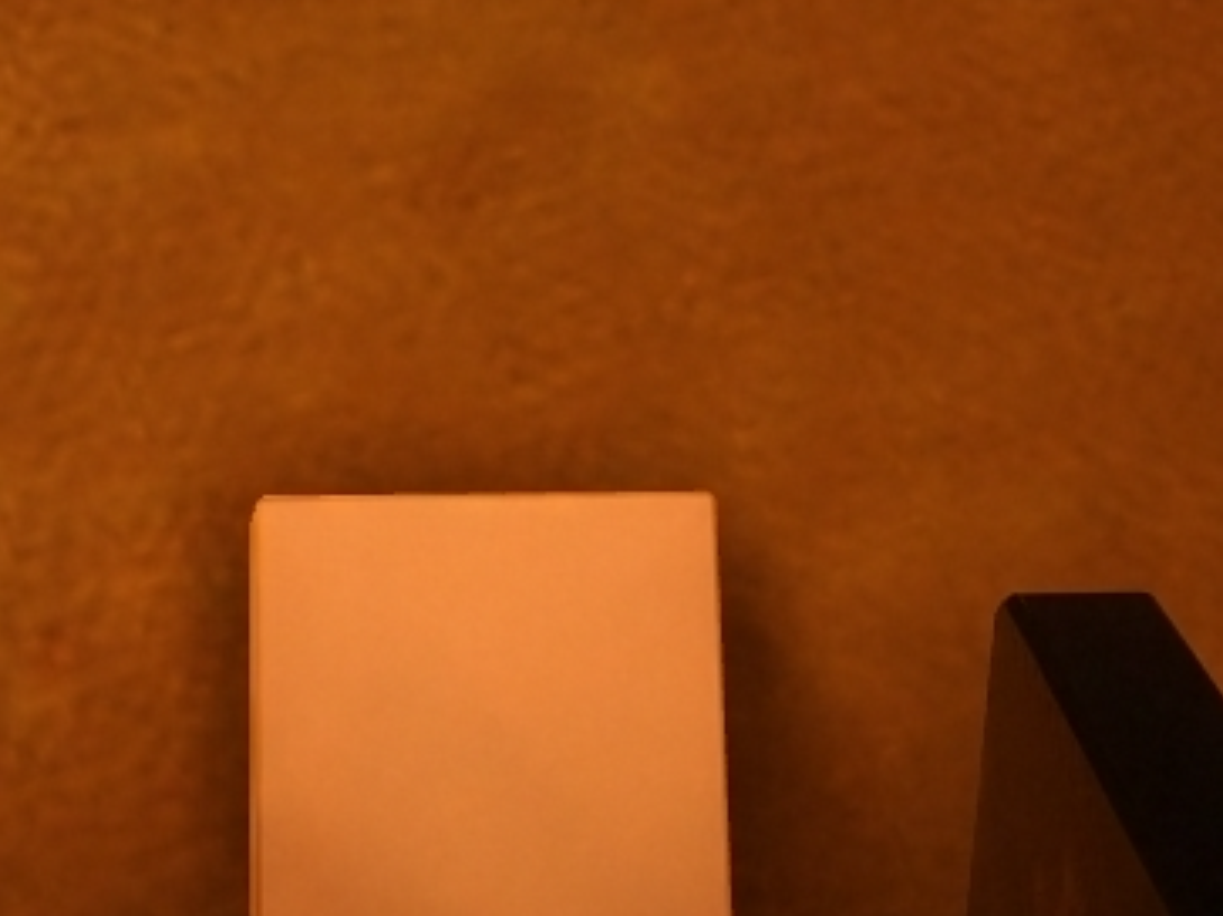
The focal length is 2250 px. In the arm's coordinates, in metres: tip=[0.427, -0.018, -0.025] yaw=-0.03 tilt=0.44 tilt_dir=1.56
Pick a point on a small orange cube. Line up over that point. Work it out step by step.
Small orange cube: at (466, 756)
Going straight down, the gripper lands at: (401, 712)
Offset right in the picture ≈ 0.003 m
Offset up in the picture ≈ -0.002 m
Picture right, in the arm's axes = (cos(yaw), sin(yaw)) = (cos(-0.03), sin(-0.03)) = (1.000, -0.030)
Picture up, in the arm's axes = (-sin(yaw), cos(yaw)) = (0.030, 1.000)
Move = offset right · picture right + offset up · picture up = 0.003 · (1.000, -0.030) + (-0.002) · (0.030, 1.000) = (0.003, -0.002) m
Target = tip + move = (0.427, -0.018) + (0.003, -0.002) = (0.430, -0.020) m
Length of the move = √(0.003² + (-0.002)²) = 0.004 m
Lined up before moving (within 0.02 m)? 0.004 < 0.02, so yes
